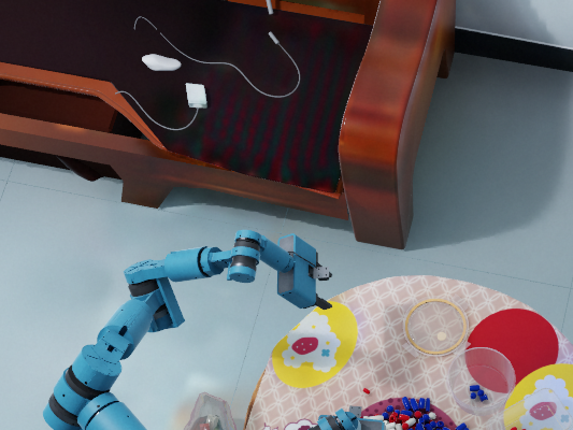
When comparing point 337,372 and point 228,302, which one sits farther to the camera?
point 228,302

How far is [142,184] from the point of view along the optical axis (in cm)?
519.8

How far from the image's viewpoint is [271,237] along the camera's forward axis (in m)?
5.24

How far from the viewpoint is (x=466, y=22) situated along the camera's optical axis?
5352 millimetres

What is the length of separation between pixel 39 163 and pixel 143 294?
4.212 ft

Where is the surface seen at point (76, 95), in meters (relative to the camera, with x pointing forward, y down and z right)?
(5.182, -0.324, -0.567)

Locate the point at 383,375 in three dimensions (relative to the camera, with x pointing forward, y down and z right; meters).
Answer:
(4.436, 0.372, 0.224)

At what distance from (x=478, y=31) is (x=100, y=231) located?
3.920ft

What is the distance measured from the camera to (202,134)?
4.98 metres

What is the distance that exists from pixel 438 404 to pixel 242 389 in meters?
0.80

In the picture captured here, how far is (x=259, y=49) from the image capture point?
508.3cm

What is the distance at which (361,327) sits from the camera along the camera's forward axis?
14.760 feet

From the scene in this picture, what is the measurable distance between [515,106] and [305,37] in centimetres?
67.5

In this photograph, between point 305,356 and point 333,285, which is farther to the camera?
point 333,285

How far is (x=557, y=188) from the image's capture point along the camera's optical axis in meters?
5.24

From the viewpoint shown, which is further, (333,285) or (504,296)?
(333,285)

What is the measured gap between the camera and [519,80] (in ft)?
17.74
